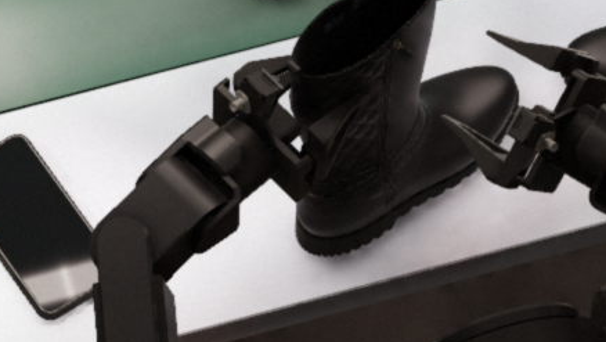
From where this photo was taken, how far away is the spot at <85, 148>, in feet? Digits only.

15.6

What distance is the black phone at <29, 229> from the camera at, in feet? Digits only.

15.4

Estimate how far from the lens the spot at <523, 313> is. In feet, please. Digits only.

13.5

What is the direct line distance between the spot at <65, 33> and the spot at <15, 316>, in feet? Digits only.

0.9

How far is the spot at <180, 2> away from the spot at <36, 252>, in feet? Digits only.

0.9

Between the black phone at <29, 229> and the spot at <523, 313>, what's the distance, in feet? Digits only.

2.3

Please report the distance between the lens and the spot at <15, 316>. In feet, please. Digits only.

15.4

I need to know: is the spot at <36, 252> over 6 ft from the camera?

Yes

